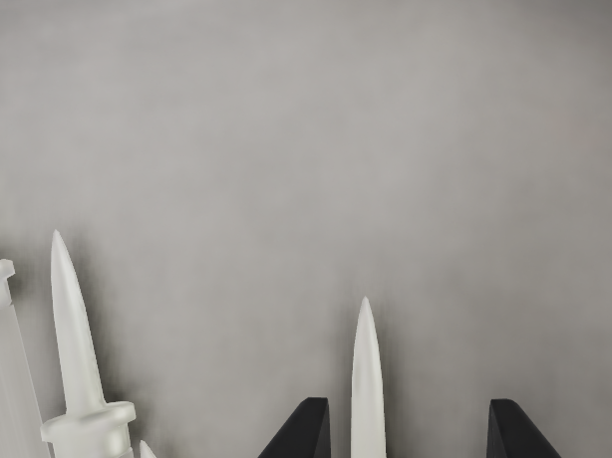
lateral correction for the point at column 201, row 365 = left
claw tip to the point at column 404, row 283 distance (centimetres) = 4
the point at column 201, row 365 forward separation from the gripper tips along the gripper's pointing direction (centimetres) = 3
